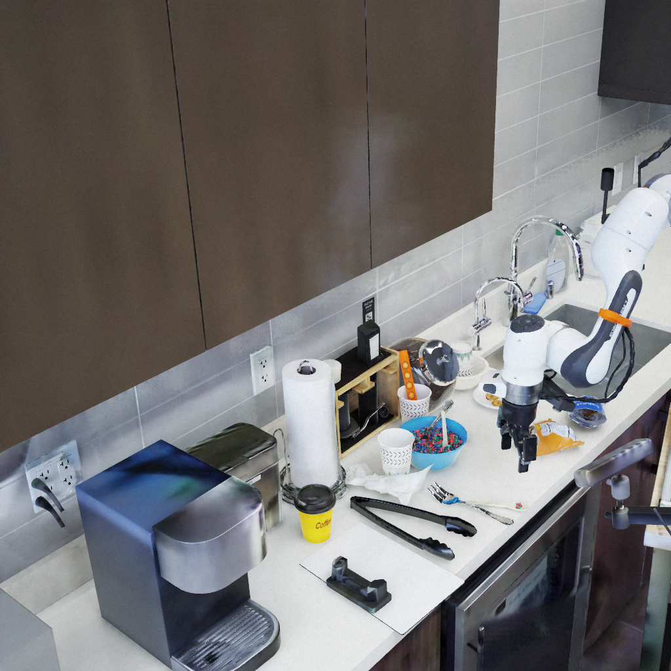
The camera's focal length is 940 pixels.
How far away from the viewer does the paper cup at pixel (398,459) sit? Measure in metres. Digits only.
2.20
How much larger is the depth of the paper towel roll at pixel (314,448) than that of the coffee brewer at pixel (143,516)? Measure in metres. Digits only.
0.48
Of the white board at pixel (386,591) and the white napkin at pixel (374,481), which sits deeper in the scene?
white napkin
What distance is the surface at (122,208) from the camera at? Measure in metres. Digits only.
1.38
